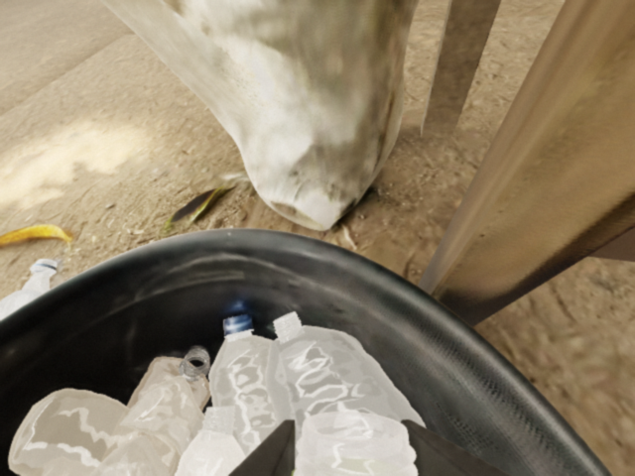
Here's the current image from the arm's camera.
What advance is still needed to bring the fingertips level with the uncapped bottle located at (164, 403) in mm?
Something like 178 mm.
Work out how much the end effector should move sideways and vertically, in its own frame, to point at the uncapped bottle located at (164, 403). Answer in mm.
Shift 156 mm to the left and 99 mm down.
